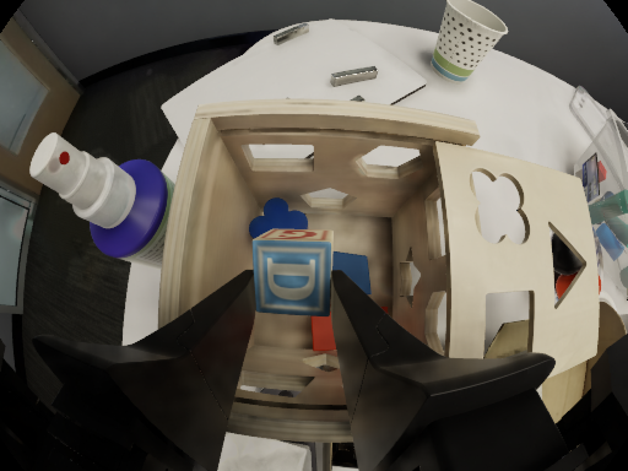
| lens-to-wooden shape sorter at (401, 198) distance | 7 inches. |
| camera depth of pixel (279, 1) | 41 inches. |
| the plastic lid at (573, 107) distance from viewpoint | 12 inches. |
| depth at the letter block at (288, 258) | 4 inches. |
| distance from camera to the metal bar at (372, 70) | 10 inches. |
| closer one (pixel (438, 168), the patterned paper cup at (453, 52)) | Pixel (438, 168). |
